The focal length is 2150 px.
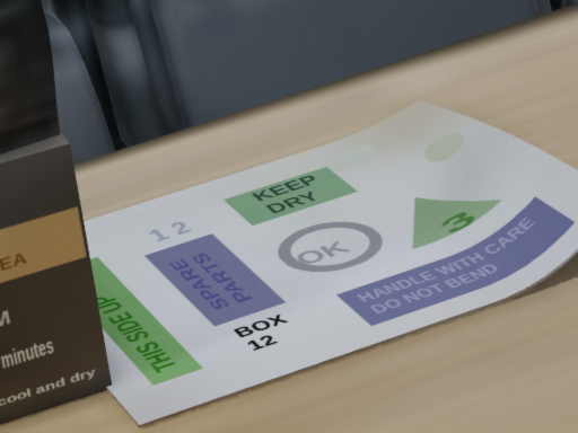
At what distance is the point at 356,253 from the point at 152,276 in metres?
0.074

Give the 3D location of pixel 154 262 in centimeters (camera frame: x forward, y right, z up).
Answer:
(79.0, -5.0, -1.7)

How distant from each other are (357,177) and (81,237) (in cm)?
16.6

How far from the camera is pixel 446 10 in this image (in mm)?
1542

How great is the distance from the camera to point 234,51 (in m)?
1.484

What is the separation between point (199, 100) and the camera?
1.480 meters

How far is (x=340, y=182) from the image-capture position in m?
0.827

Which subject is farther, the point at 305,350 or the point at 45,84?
the point at 305,350

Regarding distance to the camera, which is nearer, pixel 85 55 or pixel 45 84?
pixel 45 84

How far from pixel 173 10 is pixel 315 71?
0.378 feet

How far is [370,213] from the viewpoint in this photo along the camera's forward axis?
0.803 m

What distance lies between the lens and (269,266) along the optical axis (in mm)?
778

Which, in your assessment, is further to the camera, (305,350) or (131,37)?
(131,37)

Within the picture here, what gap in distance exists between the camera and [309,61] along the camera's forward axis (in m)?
1.507

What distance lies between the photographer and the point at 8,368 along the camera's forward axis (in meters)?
0.704

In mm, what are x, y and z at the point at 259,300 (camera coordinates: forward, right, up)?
(759, -11, -30)

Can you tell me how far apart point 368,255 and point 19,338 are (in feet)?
0.466

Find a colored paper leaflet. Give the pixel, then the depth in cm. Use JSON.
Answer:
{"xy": [408, 195], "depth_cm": 81.1}
